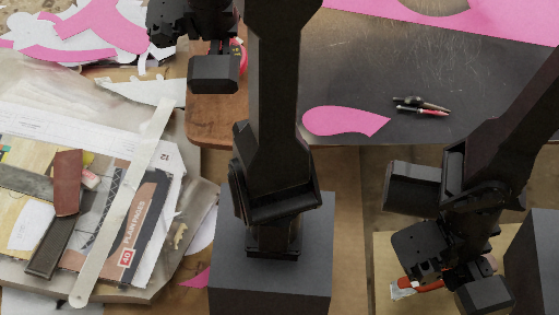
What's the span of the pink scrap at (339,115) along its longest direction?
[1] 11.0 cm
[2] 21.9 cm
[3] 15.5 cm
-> 1
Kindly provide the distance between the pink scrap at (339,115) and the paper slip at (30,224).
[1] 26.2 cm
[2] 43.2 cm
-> 2
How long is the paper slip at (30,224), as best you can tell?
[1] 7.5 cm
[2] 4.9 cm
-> 1
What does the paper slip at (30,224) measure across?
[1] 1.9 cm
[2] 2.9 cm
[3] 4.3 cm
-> 3
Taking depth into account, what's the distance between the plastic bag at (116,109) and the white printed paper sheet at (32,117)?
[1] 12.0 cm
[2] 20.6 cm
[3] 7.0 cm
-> 1
